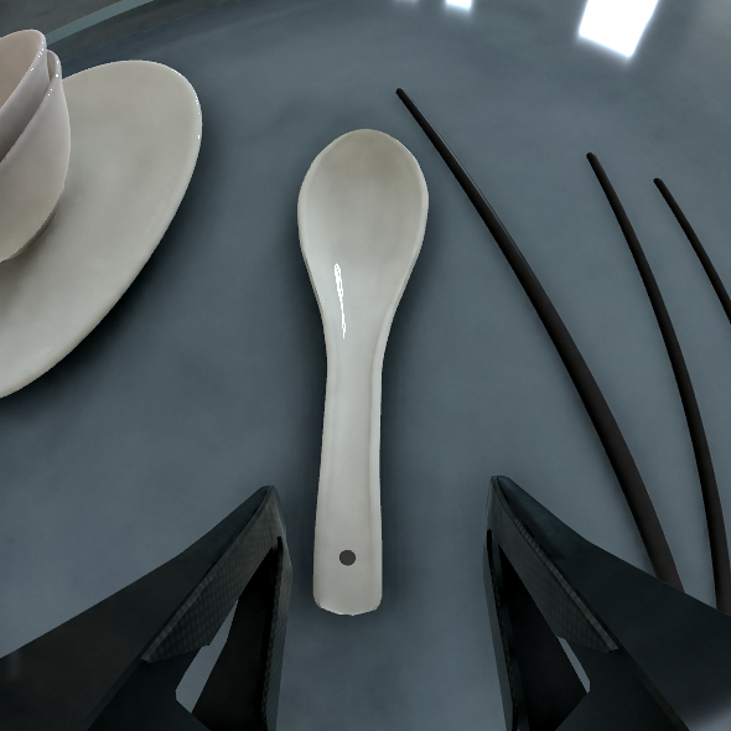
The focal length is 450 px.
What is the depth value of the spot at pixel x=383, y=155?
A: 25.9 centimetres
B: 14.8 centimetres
B
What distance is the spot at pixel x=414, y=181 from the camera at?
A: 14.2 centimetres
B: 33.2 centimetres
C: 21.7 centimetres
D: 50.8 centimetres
A
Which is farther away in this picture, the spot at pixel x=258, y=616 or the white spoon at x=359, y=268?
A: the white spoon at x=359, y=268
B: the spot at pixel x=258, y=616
A
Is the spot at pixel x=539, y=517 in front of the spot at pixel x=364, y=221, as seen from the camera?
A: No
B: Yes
B
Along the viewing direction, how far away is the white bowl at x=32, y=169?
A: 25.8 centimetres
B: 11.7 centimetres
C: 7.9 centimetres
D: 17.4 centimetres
B
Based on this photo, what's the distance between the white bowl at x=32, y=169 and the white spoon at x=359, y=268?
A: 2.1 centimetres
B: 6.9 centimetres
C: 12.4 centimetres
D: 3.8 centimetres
C
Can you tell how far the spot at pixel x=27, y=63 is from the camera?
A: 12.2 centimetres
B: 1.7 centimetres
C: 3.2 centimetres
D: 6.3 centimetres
A
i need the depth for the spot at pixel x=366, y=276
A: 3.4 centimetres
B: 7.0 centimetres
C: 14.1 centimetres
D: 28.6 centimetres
C
